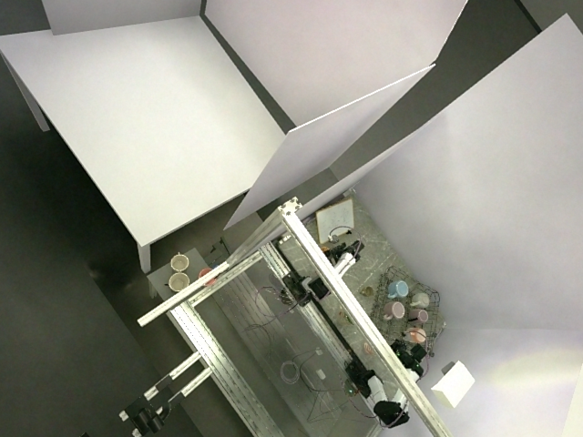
### Checking: how far is point [411, 295] from my camera right now?
It's 2.01 m away.

### Work out how far the grey wire dish rack near [376, 305] is from the camera's viewpoint.
1.80 m or so.

### What's the depth to point [372, 399]?
Approximately 1.68 m.

### camera to point [178, 309] distance pls
It's 1.45 m away.

### How far back from the lens is point [119, 299]?
Point [119, 299] sits about 2.04 m away.

